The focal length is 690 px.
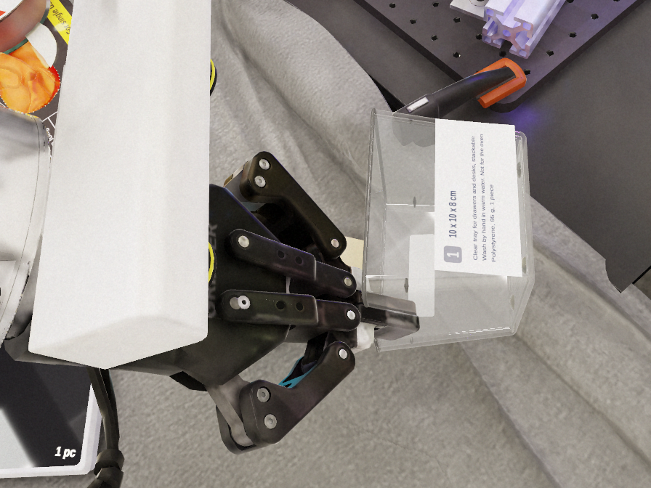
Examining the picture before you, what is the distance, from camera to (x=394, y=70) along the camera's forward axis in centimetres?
56.0

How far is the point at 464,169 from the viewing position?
1.048 ft

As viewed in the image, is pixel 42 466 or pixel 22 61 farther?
pixel 22 61

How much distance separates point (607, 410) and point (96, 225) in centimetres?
36.4

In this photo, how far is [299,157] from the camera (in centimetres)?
54.0

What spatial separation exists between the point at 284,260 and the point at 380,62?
329mm

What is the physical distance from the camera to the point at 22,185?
7.84 inches

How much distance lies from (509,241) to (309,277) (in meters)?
0.09

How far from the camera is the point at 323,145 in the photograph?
1.779 feet

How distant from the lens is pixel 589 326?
1.455ft

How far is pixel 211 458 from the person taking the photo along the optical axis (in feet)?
1.49

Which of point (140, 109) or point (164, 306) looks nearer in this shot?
point (164, 306)

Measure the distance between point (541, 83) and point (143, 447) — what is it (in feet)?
1.29

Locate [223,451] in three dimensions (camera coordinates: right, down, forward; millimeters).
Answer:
(-66, 135, 455)

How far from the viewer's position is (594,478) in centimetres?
41.5

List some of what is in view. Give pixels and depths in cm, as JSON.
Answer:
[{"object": "clear plastic box", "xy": [453, 210], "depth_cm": 31.0}]

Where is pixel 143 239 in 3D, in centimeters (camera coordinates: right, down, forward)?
(-3.9, -0.1, 15.0)

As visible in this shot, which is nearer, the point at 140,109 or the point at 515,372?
the point at 140,109
